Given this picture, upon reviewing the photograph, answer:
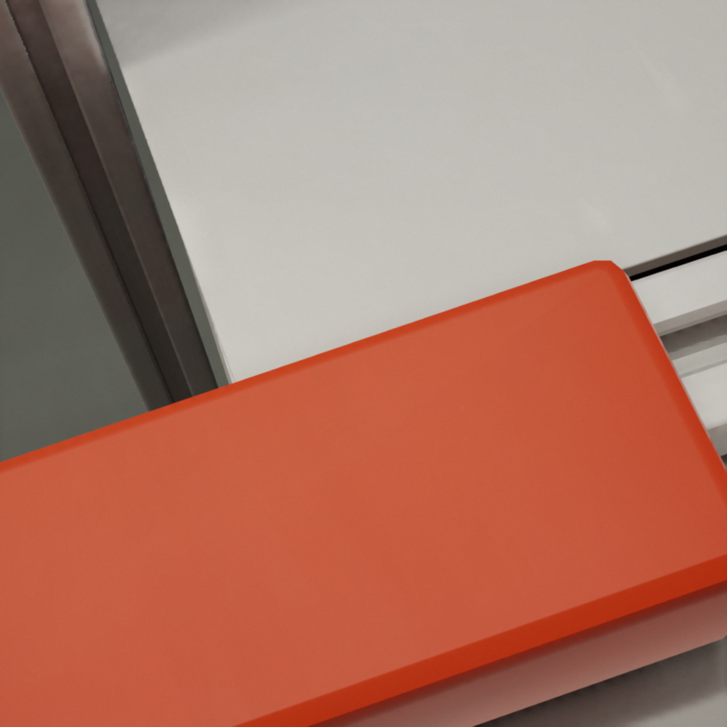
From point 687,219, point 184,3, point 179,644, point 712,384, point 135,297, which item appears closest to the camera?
point 179,644

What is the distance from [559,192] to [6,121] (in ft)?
4.182

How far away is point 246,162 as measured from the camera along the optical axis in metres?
0.317

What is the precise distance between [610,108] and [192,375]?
214 mm

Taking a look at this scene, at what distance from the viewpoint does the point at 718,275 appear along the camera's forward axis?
28.2 cm

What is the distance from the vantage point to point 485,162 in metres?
0.310

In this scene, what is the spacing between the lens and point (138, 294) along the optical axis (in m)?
0.433

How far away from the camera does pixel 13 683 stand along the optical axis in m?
0.206

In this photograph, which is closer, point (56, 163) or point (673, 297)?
point (673, 297)

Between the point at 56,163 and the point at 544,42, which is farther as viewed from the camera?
the point at 56,163

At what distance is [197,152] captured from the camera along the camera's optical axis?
32.1cm

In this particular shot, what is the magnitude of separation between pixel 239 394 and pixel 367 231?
87mm

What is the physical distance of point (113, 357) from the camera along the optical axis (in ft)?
4.063

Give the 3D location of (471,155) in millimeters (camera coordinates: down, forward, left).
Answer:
(-55, 312, -28)

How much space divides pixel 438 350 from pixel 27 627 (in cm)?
9.0

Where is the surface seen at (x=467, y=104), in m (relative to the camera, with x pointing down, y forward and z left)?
(-0.071, 0.322, -0.028)

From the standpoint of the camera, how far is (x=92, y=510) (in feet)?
0.720

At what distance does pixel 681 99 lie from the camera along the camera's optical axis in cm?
31.6

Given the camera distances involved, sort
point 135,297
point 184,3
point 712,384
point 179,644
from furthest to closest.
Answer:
point 135,297 → point 184,3 → point 712,384 → point 179,644

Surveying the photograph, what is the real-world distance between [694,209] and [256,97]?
0.123 metres

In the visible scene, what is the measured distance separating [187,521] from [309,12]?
18.8cm

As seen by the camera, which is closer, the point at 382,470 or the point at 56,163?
the point at 382,470

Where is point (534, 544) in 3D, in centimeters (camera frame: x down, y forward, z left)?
(3.1, 20.5, -3.0)
